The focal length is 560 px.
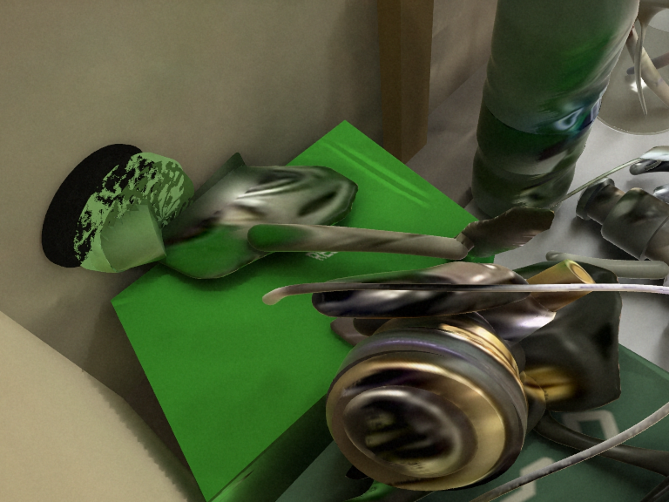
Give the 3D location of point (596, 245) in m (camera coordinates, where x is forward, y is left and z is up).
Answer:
(0.360, -0.171, 0.004)

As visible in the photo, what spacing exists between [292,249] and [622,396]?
0.501 ft

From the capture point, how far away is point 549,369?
215 millimetres

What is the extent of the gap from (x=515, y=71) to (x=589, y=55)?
34mm

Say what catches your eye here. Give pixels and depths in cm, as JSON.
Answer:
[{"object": "fishing reel", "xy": [240, 213], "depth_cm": 28.0}]

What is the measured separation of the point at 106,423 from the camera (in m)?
0.23

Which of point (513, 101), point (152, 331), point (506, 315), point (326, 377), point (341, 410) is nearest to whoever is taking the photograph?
point (341, 410)

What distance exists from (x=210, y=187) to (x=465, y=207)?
18.0cm

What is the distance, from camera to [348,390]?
0.17m

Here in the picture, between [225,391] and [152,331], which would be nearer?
[225,391]

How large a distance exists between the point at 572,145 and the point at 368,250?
14.1 cm

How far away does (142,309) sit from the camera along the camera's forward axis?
27.2 centimetres

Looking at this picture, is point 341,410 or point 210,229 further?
point 210,229

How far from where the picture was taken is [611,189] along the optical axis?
0.35 meters

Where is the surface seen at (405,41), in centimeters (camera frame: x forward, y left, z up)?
(32.5, -4.1, 12.1)

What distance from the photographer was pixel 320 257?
0.28 m

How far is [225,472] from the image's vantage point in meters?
0.23

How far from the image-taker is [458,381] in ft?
0.52
